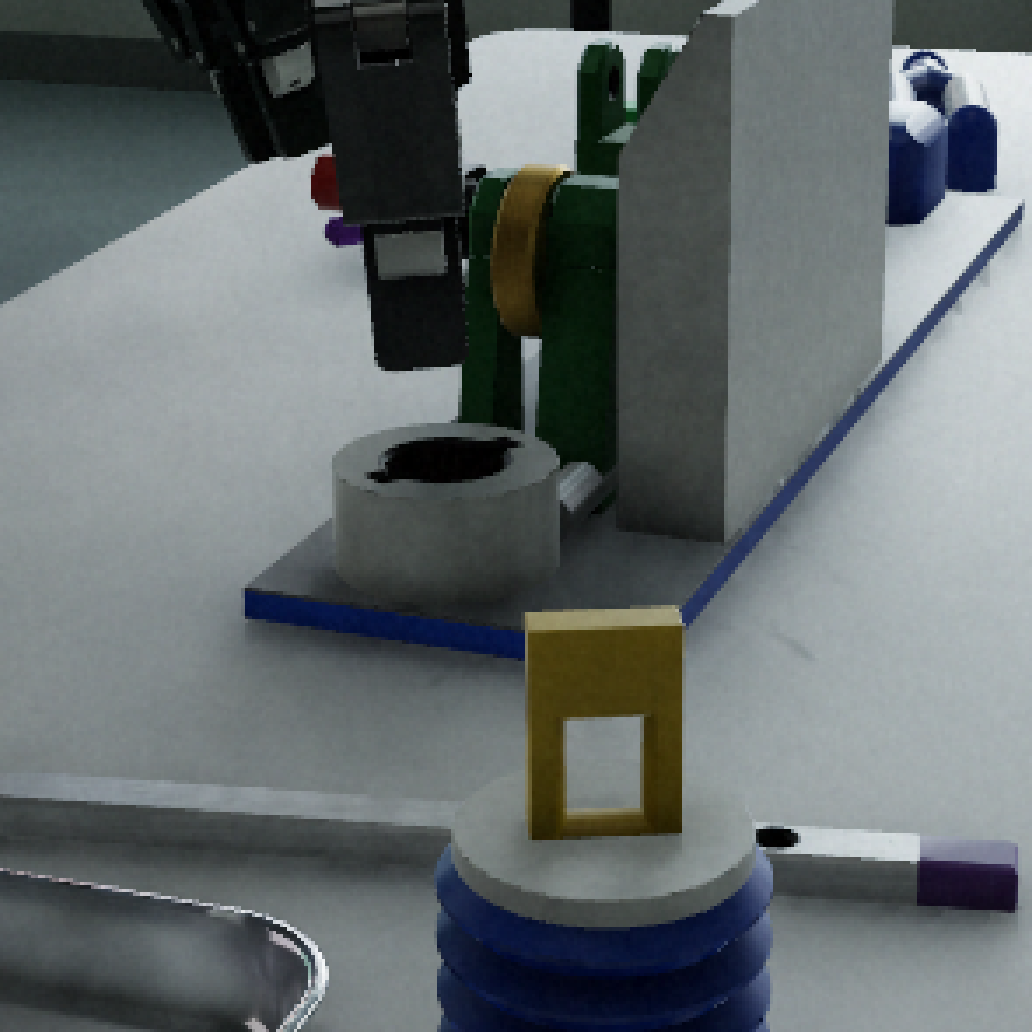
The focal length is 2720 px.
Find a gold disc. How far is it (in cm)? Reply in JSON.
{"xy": [522, 218], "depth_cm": 72.5}
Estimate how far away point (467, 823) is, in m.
0.450
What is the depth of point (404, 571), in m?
0.678
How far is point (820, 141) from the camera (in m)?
0.763
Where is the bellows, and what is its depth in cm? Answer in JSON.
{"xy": [596, 876], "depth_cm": 43.2}
